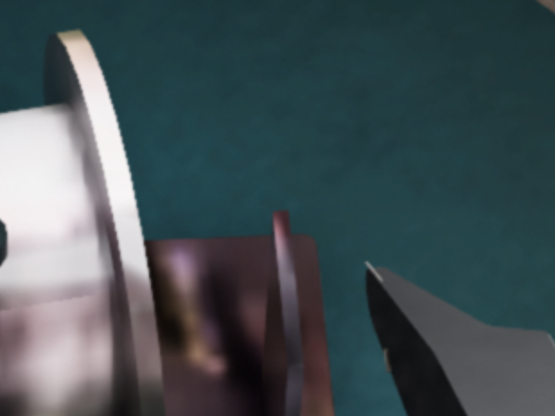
Query: Looking at this photo, what's the depth of the point at (309, 183), in centimetres? Roughly is fine.
Result: About 60 cm from the camera.
Query: Looking at this photo, what's the depth of the point at (2, 86), in centimetres? Roughly is fine.
Result: About 61 cm from the camera.
Query: Looking at this photo, what's the depth of the point at (496, 137), in centimetres? Roughly is fine.
Result: About 61 cm from the camera.
Query: Looking at this photo, what's the depth of the point at (369, 45), in centimetres? Roughly is fine.
Result: About 61 cm from the camera.
Query: Looking at this photo, what's the depth of the point at (72, 359), in centimetres? Roughly is fine.
Result: About 52 cm from the camera.
Query: Looking at this photo, what's the depth of the point at (175, 40), in centimetres? Roughly is fine.
Result: About 61 cm from the camera.
Query: What is the depth value of the point at (158, 307), in centimetres? Roughly is fine.
Result: I'd estimate 58 cm.
